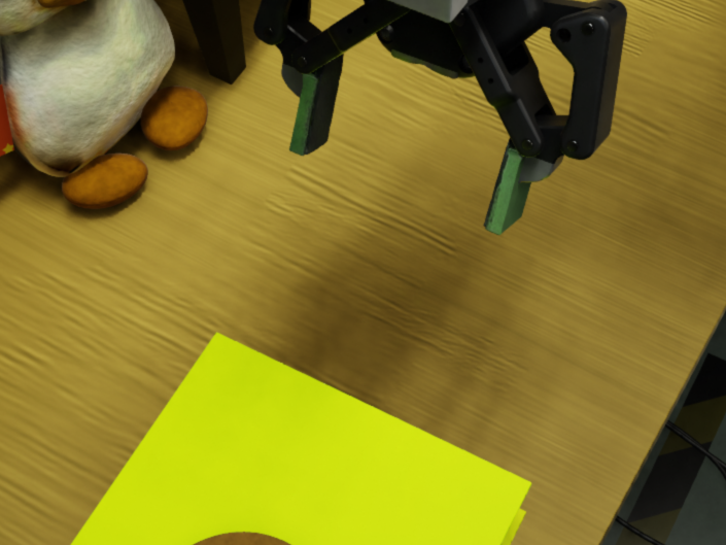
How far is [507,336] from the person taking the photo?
0.773m

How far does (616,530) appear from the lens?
4.884 feet

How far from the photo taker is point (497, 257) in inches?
31.62

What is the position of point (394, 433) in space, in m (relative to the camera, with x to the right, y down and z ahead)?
(0.015, 0.077, 0.609)

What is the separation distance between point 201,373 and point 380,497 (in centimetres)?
11.1

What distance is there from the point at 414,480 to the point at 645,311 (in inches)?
9.73

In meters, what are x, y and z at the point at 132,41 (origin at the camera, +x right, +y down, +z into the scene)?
(-0.141, -0.141, 0.778)

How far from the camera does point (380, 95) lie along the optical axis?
87.7cm

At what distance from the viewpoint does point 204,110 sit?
0.855 meters

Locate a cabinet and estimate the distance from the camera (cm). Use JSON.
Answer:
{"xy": [225, 54], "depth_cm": 86.6}

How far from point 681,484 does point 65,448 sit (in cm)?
96.2

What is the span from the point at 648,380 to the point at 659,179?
14.9cm

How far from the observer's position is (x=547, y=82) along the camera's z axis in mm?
877

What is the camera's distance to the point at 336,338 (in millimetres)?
777

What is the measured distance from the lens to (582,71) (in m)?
0.489

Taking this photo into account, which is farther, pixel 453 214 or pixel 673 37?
pixel 673 37

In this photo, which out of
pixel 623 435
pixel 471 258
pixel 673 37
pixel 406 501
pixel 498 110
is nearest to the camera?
pixel 498 110

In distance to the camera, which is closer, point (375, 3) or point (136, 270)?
point (375, 3)
